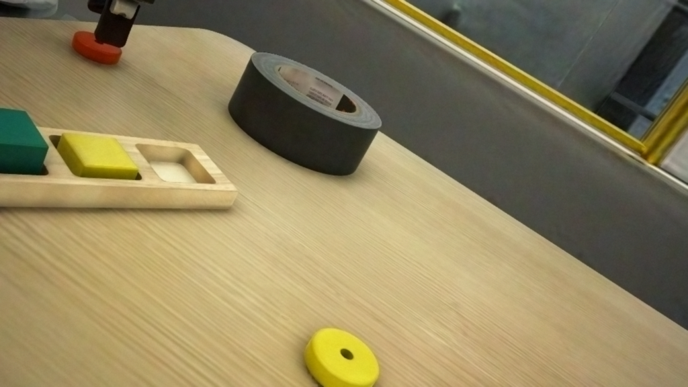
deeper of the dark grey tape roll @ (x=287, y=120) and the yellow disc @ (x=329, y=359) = dark grey tape roll
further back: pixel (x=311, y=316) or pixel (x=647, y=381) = pixel (x=647, y=381)
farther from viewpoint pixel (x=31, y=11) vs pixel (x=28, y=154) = pixel (x=31, y=11)
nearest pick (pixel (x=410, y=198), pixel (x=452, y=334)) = pixel (x=452, y=334)
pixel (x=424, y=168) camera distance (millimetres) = 680
